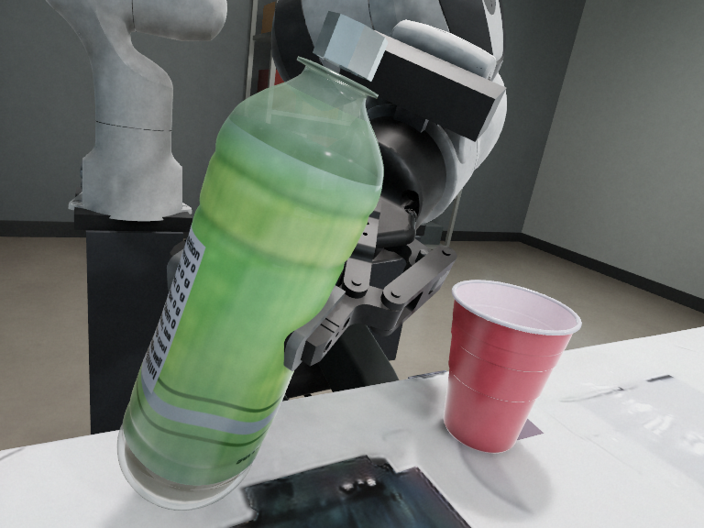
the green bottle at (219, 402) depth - 182mm
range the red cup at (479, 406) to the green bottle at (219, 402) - 214mm
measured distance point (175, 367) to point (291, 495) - 144mm
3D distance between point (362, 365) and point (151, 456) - 671mm
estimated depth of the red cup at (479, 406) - 331mm
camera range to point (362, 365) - 847mm
